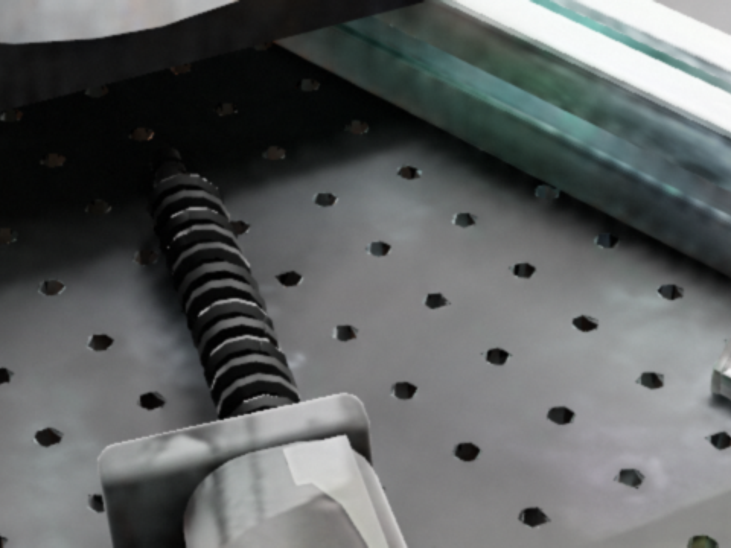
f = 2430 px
Query: Looking at this photo, what's the depth of the point at (277, 483) in centimeters? Roughly is fine.
Result: It's roughly 46 cm from the lens.
Query: Please estimate how far the point at (259, 279) lies from the point at (707, 399). Answer in centimeters. Roughly is fine.
Result: approx 11 cm
Query: What's the straight distance from the point at (375, 347) over to the point at (3, 108) in centimeters? Roughly is fine.
Result: That's roughly 11 cm.
Query: how far between the point at (646, 124) and the point at (277, 483)
Answer in centimeters. Roughly is fine.
Result: ~17 cm
Query: In this picture, how far from the camera is the point at (259, 279) in centimeters? Roughly is fine.
Result: Maybe 58 cm.
Query: Can you tell how far the point at (707, 399) is from the camera in centimeters? Roughly is fine.
Result: It's roughly 55 cm from the lens.
Query: How far is the point at (375, 347) from where the picture was taken in centimeters? Roughly is fine.
Result: Estimated at 56 cm.
